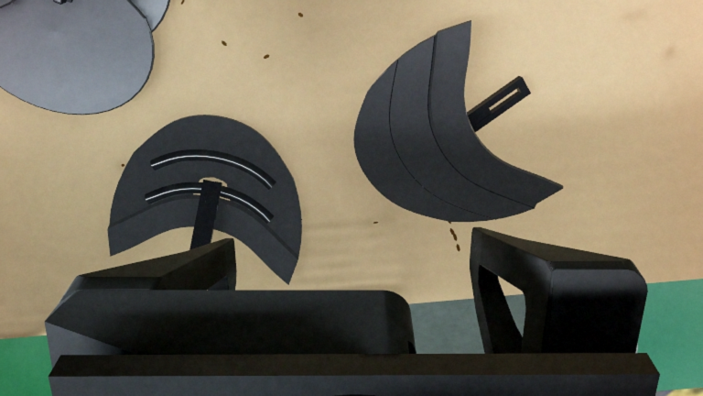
- What is the depth value of the surface at x=173, y=269, in metres? No need to be exact. Answer in JSON.
- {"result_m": 0.16}
- Checking: how far is the surface at x=440, y=335 from my camera right now, in metres? No need to be exact. Answer in JSON.
- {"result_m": 0.44}
- In three-dimensional space, how far apart are the surface at x=363, y=153 and the surface at x=204, y=39, in metres? No need to be exact. Answer in JSON.
- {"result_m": 0.07}
